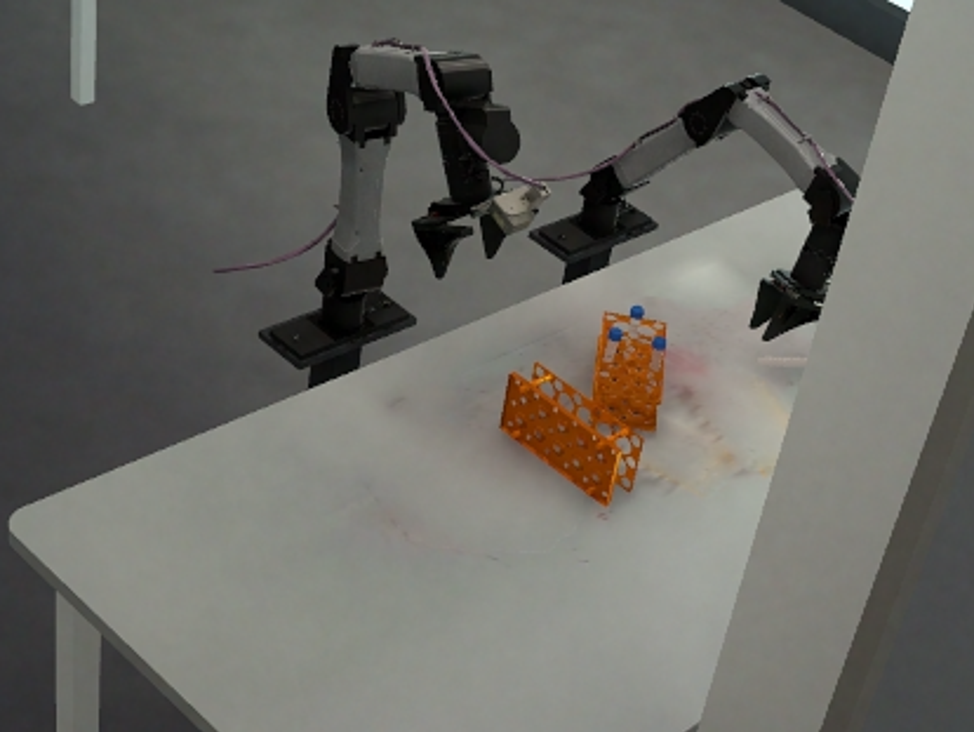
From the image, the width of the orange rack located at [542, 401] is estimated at 0.1 metres.
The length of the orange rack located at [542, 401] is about 0.2 metres.
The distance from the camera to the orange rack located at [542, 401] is 2.6 metres.
